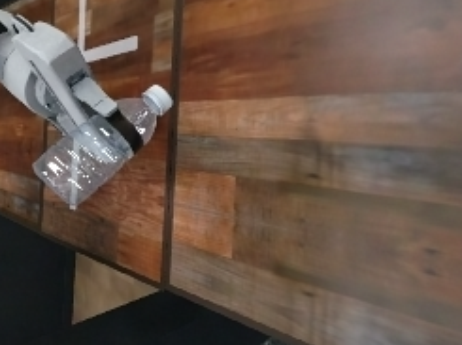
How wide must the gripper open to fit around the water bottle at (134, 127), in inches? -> ~2.4 inches
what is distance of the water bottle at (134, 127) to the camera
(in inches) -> ~14.6 inches
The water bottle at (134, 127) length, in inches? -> ~5.4 inches
